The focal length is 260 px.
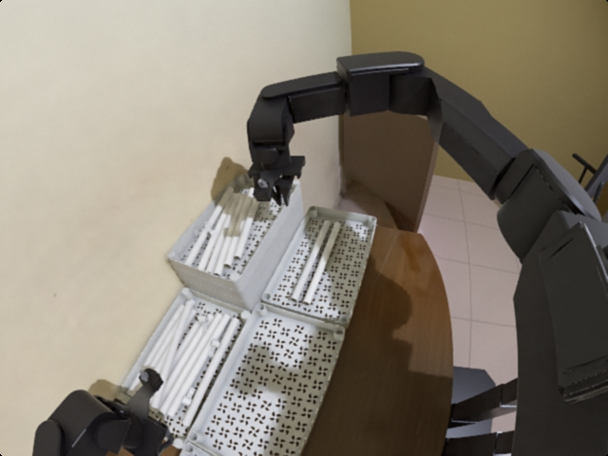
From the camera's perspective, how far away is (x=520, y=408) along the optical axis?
0.442 feet

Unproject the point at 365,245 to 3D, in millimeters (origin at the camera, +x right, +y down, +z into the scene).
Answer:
(163, 47, 680)

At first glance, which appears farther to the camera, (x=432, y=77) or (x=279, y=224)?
(x=279, y=224)

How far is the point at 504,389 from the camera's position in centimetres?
30.5

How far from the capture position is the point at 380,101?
42.9 cm

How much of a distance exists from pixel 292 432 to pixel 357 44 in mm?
2230

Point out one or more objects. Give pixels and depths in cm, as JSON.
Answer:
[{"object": "white tray", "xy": [256, 321], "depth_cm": 54.7}, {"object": "white rod", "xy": [244, 236], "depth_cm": 57.0}]

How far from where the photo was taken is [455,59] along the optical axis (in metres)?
1.446

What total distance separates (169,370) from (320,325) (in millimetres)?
339

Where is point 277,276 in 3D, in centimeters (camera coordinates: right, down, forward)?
(-6.4, 11.9, 62.7)

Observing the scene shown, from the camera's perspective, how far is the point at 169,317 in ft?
1.787

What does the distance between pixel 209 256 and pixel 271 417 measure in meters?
0.358

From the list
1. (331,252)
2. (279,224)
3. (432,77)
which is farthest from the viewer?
(331,252)

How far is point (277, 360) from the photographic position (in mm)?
478

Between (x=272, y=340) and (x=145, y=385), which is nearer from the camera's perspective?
(x=145, y=385)

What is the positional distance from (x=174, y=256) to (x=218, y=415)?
0.348 meters

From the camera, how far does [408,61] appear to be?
1.245 feet

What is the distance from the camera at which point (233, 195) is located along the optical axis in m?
0.687
